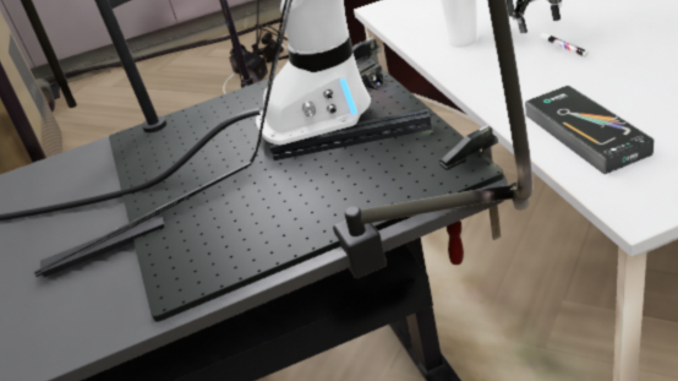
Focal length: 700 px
| the spot at (442, 114) z distance from camera (m) | 2.85 |
| the black hex key set box at (567, 109) z distance from camera (m) | 1.28 |
| the spot at (574, 320) z distance from camera (m) | 1.85 |
| the spot at (406, 168) z distance from camera (m) | 1.21 |
